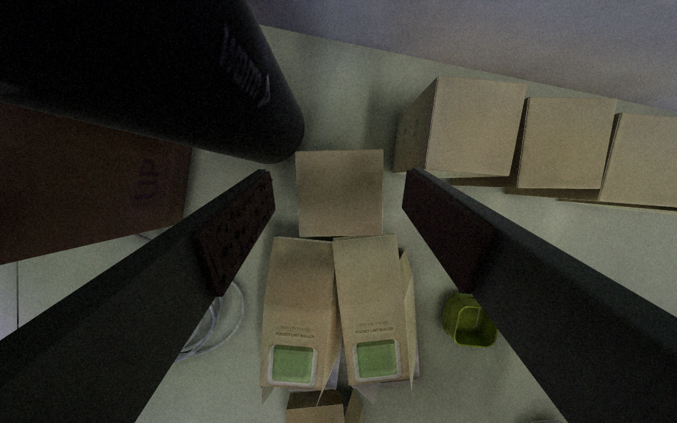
Operator: From the camera's point of view, which is nearer: the coiled charger cable @ 204,340 or the point at 451,270?
Robot: the point at 451,270
Operator: Depth reading at the open cream box @ 298,319?
Robot: 15.2cm
Operator: I want to know how far the coiled charger cable @ 204,340 is from the point at 451,270.
Robot: 22.5cm
Operator: Which is closer to where the photo was taken from, the point at 398,103 or the point at 197,421?
Robot: the point at 398,103
Operator: Find the distance between the open cream box @ 298,319 and the point at 41,137.
Robot: 16.0cm
Operator: what is distance of the point at 410,72 to the camera
Robot: 17.2cm
Operator: Depth comparison between the point at 18,38 and the point at 41,137: which is farther?
Robot: the point at 41,137
Operator: How far into the scene is the point at 462,361, counting from the camera?
Robot: 21.2cm
